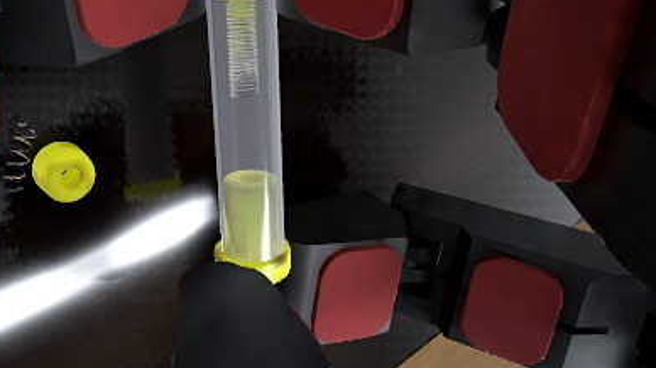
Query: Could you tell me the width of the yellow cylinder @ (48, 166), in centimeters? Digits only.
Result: 1.8
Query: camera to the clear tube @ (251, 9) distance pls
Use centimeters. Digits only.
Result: 14.3
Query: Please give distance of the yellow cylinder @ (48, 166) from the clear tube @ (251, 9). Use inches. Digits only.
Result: 2.8
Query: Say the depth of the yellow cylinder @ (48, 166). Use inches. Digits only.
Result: 6.2
